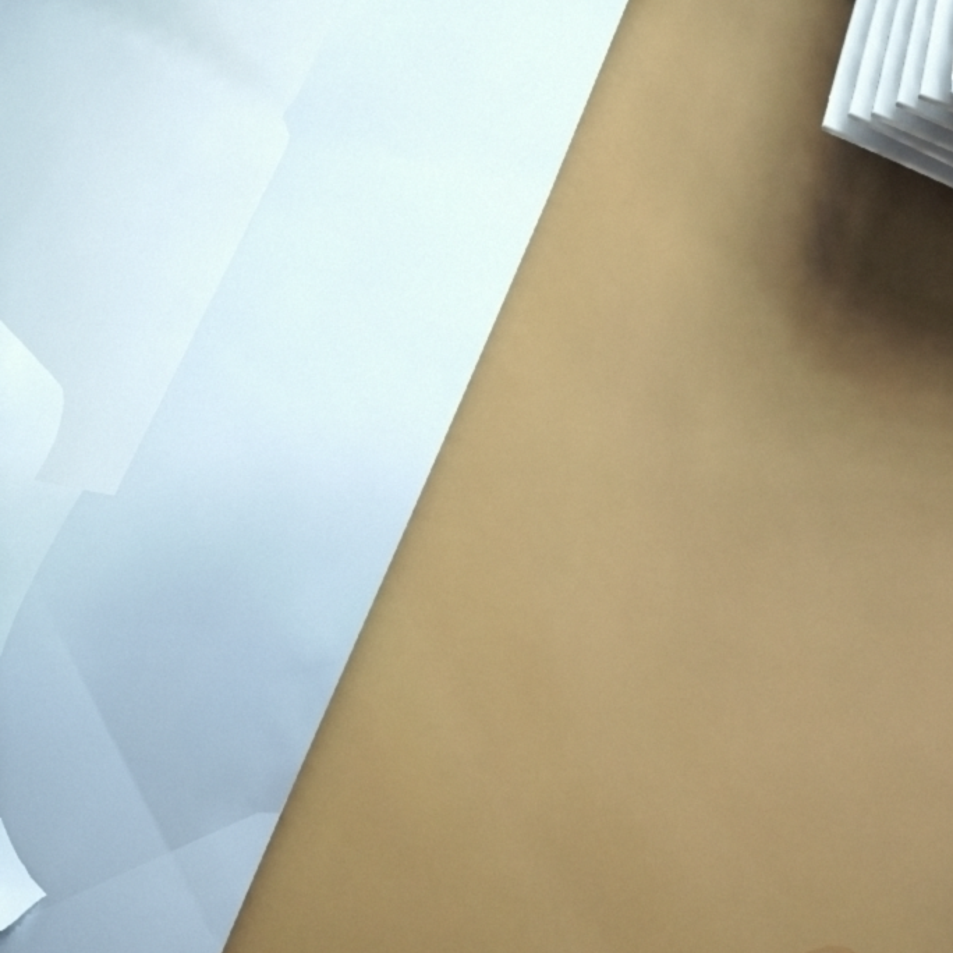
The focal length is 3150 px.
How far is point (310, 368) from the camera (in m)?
0.439
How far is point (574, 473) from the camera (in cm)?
43.7
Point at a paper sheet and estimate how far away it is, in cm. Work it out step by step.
Pixel: (454, 166)
Edge pixels: (154, 414), (406, 523)
Apparent size = sqrt((406 - 154)^2 + (523 - 414)^2) = 275 px
Physical size: about 3.9 cm
Distance from the camera = focal length * physical size / apparent size = 3150 * 3.9 / 275 = 44.7 cm
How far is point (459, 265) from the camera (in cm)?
45.0
